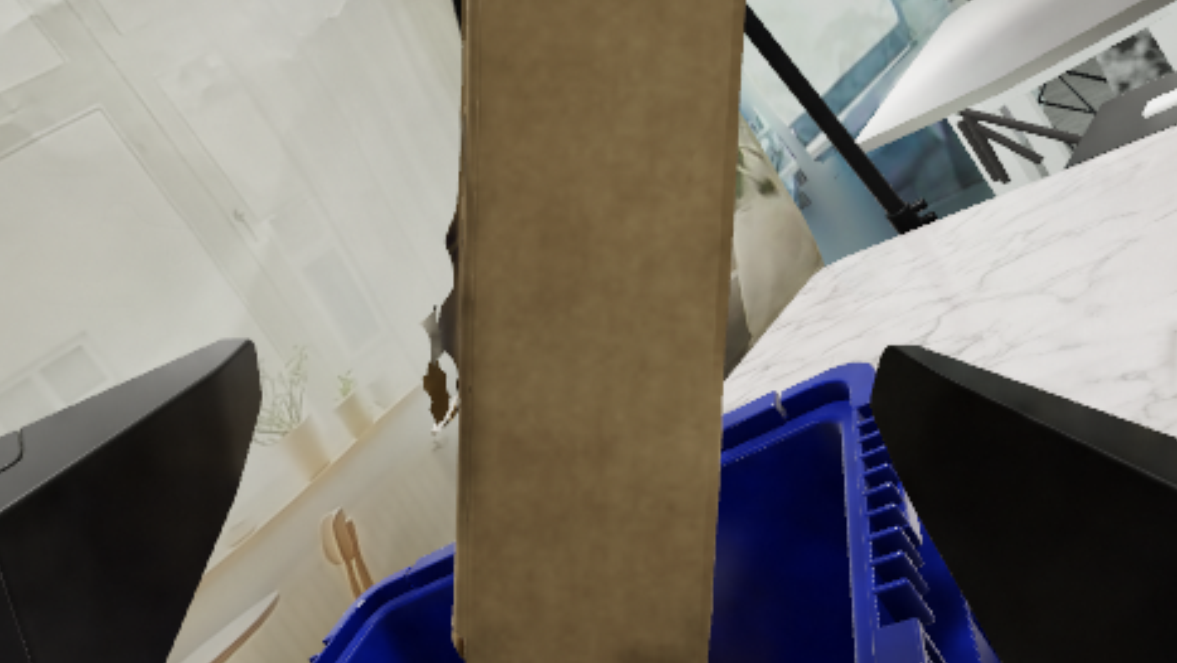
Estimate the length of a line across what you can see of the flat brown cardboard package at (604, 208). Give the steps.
Real size ≈ 3.2 cm
Edges: (456, 199), (733, 217)
Size in the image = √((733 - 456)² + (217 - 199)²) = 278 px
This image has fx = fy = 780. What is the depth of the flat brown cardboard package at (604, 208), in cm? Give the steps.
Distance = focal length × real size / size in the image = 780 × 3.2 / 278 = 9.0 cm
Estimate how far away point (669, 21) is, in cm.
8.8
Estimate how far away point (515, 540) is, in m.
0.094
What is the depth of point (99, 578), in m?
0.072
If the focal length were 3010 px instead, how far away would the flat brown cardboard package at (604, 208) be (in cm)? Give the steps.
Distance = focal length × real size / size in the image = 3010 × 3.2 / 278 = 34.6 cm
